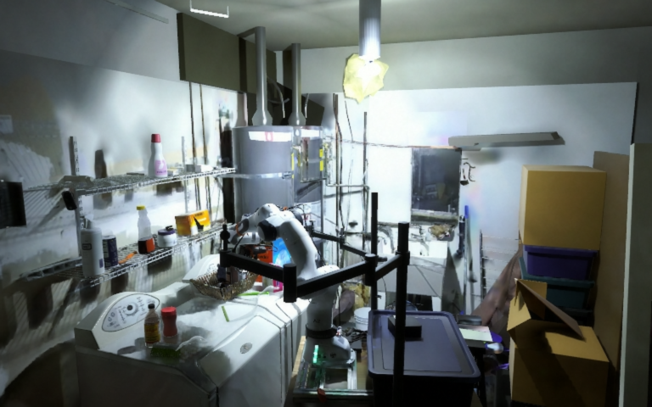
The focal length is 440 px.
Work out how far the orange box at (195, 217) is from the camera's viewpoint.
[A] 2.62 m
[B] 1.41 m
A
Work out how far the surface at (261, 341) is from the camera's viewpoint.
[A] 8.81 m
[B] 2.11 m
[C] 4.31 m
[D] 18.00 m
B
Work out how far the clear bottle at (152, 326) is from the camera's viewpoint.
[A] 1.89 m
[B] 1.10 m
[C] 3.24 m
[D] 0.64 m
A
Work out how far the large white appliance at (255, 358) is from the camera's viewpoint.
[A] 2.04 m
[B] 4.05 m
A
